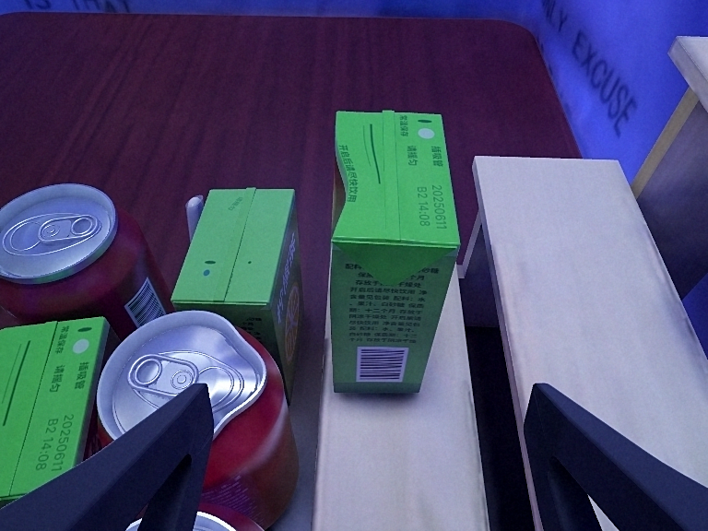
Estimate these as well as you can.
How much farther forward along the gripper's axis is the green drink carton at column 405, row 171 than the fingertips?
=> 7.8 centimeters
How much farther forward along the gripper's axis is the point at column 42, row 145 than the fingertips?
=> 33.2 centimeters
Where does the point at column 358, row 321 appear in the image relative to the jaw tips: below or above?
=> above
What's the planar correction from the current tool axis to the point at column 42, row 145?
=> left by 27.0 centimeters, down by 3.6 centimeters
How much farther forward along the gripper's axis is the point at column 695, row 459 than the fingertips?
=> 2.8 centimeters
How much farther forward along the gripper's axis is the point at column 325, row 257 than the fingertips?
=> 22.9 centimeters
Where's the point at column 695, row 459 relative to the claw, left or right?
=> right
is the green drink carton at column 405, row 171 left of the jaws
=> no
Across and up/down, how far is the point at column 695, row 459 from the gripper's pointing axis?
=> right by 10.3 centimeters, down by 4.8 centimeters
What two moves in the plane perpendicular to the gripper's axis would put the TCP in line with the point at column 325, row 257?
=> left by 2.7 centimeters, down by 8.5 centimeters
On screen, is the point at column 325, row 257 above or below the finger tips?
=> above
